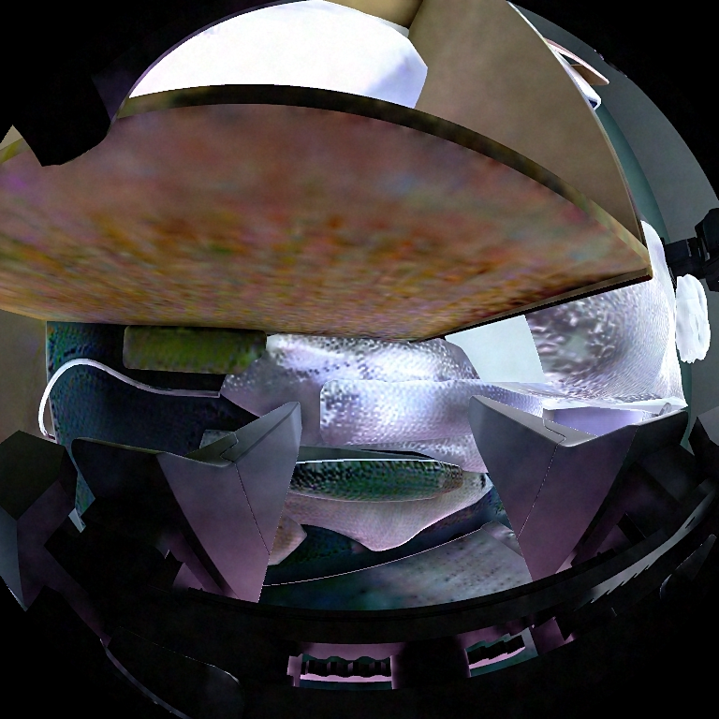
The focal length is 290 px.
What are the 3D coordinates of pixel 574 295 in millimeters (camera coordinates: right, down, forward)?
(40, -12, 43)

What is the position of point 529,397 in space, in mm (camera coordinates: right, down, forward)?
(85, 19, 127)

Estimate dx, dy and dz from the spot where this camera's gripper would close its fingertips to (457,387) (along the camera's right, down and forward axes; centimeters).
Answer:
(3.2, -0.9, 1.0)

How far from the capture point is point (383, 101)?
0.047ft

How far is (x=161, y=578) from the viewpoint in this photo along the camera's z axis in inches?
1.21

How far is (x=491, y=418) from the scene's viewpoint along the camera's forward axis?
8.9 centimetres

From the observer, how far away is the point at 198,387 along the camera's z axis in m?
0.11

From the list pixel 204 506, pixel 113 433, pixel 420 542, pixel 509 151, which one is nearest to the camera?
pixel 509 151

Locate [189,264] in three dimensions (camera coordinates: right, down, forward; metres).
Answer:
(-0.028, -0.015, 0.040)

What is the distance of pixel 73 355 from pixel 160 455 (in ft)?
0.43

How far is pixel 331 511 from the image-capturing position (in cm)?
12.0

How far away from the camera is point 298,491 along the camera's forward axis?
0.337 feet

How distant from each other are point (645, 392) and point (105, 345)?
0.24 meters

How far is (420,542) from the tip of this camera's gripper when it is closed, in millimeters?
87

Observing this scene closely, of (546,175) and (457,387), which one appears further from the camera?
(457,387)

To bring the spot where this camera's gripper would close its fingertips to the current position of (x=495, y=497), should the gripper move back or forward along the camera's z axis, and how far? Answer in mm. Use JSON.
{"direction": "forward", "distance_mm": 37}

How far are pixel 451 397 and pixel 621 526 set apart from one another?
3.37 inches

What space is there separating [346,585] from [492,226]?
145 millimetres

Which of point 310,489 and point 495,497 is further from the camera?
point 495,497

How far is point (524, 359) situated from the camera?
0.10 meters

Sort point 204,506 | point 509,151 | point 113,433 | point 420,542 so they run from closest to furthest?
point 509,151
point 204,506
point 113,433
point 420,542

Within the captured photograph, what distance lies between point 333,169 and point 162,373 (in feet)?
0.41

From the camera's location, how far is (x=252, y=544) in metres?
0.06

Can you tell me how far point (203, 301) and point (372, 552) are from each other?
14.0cm

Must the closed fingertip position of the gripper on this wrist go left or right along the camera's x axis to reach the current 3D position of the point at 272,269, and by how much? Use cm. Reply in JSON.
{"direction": "left", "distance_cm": 2.4}

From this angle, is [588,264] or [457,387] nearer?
[588,264]

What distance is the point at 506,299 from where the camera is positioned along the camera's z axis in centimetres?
4.9
